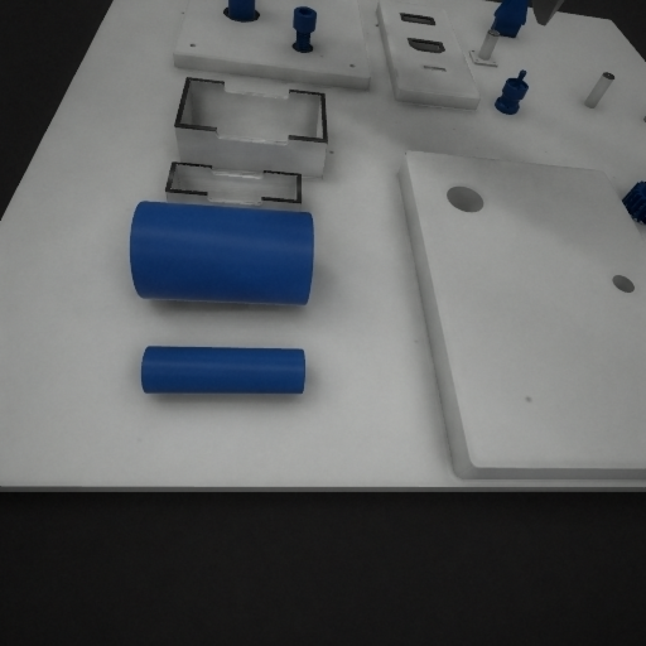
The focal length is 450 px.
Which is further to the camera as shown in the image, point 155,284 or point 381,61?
point 381,61

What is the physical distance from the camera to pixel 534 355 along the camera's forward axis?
0.517 ft

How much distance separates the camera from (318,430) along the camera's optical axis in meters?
0.146

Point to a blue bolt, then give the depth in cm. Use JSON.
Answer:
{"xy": [303, 20], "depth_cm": 24.7}

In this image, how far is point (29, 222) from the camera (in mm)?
176

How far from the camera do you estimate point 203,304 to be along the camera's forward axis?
16.7 centimetres

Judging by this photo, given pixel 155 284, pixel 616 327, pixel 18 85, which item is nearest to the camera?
pixel 155 284

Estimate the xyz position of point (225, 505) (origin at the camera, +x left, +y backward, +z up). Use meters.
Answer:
(0.030, -0.137, -0.056)

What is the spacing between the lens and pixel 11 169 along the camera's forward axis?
0.202 m

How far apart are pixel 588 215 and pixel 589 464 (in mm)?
122

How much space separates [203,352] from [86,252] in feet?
0.238

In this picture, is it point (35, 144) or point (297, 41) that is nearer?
point (35, 144)

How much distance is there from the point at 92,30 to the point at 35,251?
0.618 ft

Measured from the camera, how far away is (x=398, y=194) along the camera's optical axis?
8.52 inches

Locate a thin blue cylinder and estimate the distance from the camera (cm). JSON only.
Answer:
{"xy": [203, 374], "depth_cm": 13.6}

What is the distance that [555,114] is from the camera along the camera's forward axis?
28.0cm

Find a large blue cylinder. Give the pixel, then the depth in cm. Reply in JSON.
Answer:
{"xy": [218, 250], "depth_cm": 14.3}

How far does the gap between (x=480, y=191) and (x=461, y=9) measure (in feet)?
0.778

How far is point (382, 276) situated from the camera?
18.6cm

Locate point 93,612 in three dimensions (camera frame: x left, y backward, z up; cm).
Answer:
(6.0, -11.8, -7.6)
